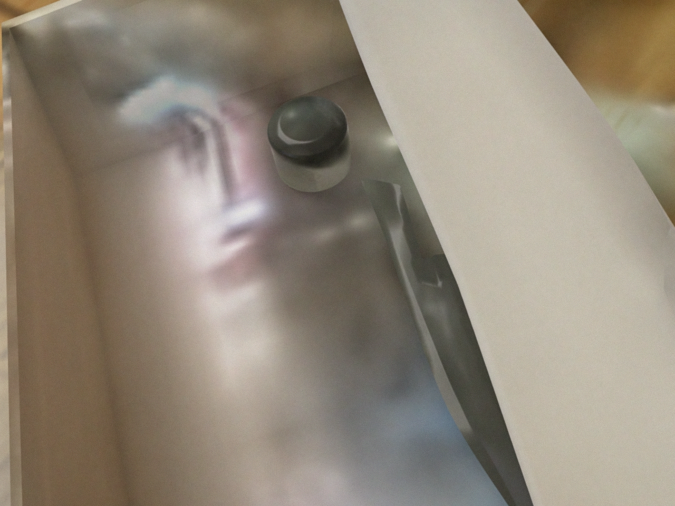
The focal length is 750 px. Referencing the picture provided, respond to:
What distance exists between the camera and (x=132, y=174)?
221 mm

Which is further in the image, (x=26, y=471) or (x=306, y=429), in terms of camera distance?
(x=306, y=429)

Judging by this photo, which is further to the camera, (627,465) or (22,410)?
(22,410)

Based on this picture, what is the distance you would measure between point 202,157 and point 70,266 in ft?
0.169

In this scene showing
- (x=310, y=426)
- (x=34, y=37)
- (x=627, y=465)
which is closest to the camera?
(x=627, y=465)

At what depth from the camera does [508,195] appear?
0.126 m

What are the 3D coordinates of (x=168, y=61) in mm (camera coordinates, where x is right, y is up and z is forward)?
(-47, 53, 208)

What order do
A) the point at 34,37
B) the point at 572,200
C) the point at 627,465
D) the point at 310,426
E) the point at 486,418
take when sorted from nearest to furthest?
the point at 627,465 < the point at 572,200 < the point at 486,418 < the point at 310,426 < the point at 34,37

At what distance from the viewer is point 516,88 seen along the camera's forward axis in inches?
5.41

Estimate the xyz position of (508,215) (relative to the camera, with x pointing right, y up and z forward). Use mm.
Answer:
(28, 6, 124)

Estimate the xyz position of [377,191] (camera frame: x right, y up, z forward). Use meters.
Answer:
(0.010, 0.016, 0.198)

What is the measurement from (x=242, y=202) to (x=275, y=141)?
22 millimetres

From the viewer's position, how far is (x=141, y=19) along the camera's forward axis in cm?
20.1

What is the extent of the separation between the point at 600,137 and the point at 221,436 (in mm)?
107

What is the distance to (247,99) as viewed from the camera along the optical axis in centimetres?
22.6

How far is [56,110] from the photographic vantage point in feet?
0.695

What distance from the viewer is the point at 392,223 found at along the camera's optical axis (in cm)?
19.2

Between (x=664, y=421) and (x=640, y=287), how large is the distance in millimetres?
22

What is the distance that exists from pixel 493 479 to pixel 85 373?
0.311 ft

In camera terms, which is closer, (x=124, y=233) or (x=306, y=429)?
(x=306, y=429)

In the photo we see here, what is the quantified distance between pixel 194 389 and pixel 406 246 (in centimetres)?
6.3

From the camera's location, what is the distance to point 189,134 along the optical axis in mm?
226

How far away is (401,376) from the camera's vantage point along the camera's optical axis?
0.180m
